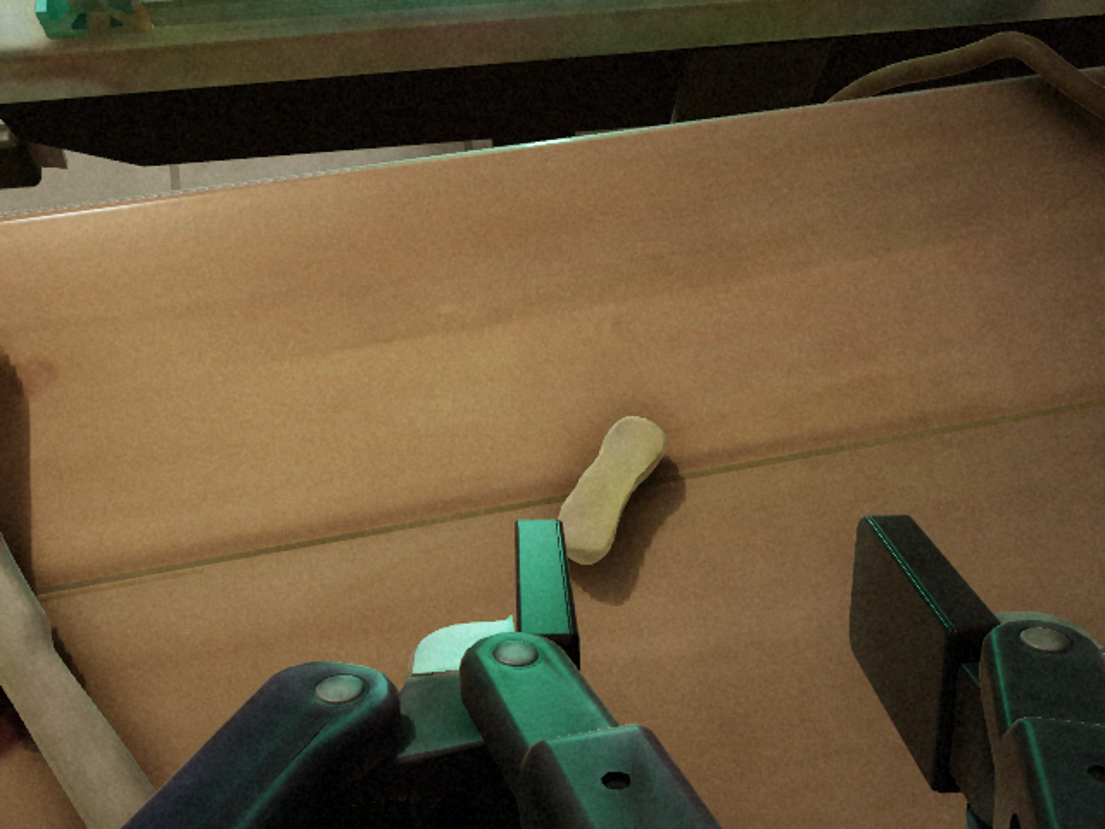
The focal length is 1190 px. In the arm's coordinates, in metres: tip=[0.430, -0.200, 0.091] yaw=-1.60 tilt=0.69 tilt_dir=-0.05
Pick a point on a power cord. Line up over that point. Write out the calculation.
Power cord: pixel (1069, 75)
Where the gripper would land: (653, 644)
Gap right in the picture: about 0.101 m
Gap up in the picture: about 0.125 m
Picture right, in the arm's axes = (cos(yaw), sin(yaw)) = (cos(-1.60), sin(-1.60)) = (-0.029, -1.000)
Picture up, in the arm's axes = (-sin(yaw), cos(yaw)) = (1.000, -0.029)
Move = gap right * picture right + gap up * picture up = 0.101 * (-0.029, -1.000) + 0.125 * (1.000, -0.029) = (0.122, -0.105) m
Goal = tip + move = (0.430, -0.200) + (0.122, -0.105) = (0.552, -0.305) m
Distance to move = sqrt(0.122^2 + (-0.105)^2) = 0.161 m
Lined up before the move (within 0.02 m)? 0.161 >= 0.02, so no
